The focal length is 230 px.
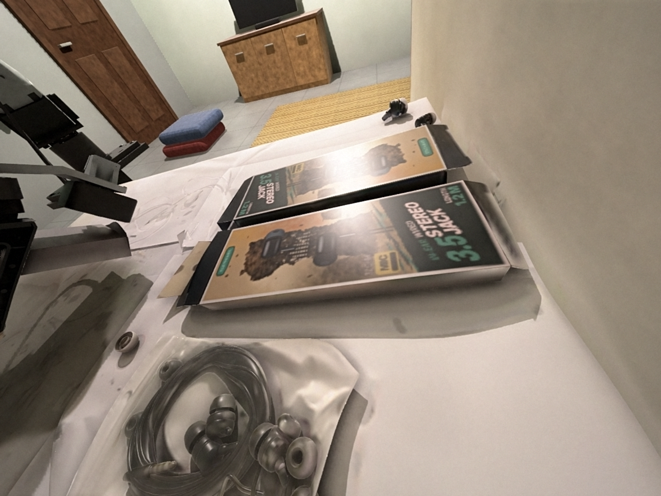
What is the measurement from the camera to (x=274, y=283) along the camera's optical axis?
0.144 meters

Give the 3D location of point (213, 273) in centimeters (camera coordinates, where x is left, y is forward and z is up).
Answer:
(8.6, 17.0, -1.9)

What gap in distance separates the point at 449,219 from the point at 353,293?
0.227 feet

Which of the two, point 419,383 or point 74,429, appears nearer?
point 419,383

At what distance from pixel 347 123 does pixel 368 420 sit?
0.330 metres

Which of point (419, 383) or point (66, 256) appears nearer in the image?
point (419, 383)

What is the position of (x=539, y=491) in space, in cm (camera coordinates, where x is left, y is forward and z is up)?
(-6.7, 7.4, -7.8)

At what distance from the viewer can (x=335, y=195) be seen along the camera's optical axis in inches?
7.19

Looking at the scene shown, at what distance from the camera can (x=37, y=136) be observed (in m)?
0.401

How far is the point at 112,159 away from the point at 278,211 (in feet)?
1.740

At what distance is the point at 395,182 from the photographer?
6.66 inches

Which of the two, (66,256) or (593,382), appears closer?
(593,382)

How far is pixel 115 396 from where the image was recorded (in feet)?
0.477

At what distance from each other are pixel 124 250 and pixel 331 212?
0.193 meters

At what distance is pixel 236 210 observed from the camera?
220mm

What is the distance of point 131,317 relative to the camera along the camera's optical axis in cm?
18.8

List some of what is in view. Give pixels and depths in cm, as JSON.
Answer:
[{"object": "earphone box", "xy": [293, 256], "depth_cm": 15.4}, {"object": "black earbud", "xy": [393, 112], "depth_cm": 27.2}]

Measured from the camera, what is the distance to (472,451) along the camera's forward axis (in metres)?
0.085
